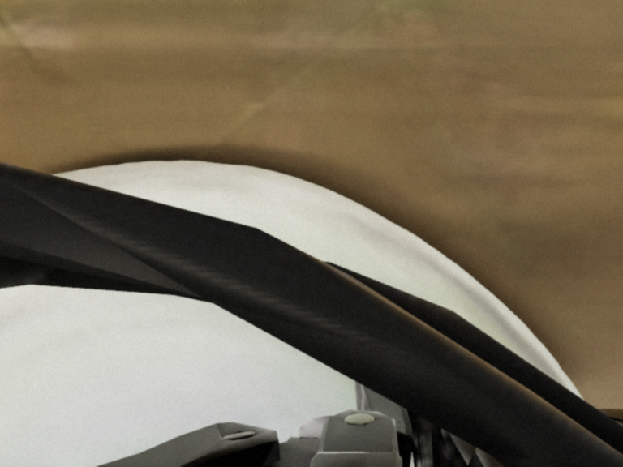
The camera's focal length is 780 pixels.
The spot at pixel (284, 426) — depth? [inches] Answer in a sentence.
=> The distance from the camera to the spot at pixel (284, 426) is 7.1 inches.
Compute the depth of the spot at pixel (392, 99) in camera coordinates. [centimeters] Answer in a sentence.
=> The camera is separated from the spot at pixel (392, 99) by 18.4 centimeters.
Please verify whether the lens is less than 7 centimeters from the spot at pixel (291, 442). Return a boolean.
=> false
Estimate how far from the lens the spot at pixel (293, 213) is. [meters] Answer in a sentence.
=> The depth of the spot at pixel (293, 213) is 0.161 meters.
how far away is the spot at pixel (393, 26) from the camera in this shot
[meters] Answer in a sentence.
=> The distance between the lens and the spot at pixel (393, 26) is 0.184 meters.
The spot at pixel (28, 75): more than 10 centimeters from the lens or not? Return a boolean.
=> true
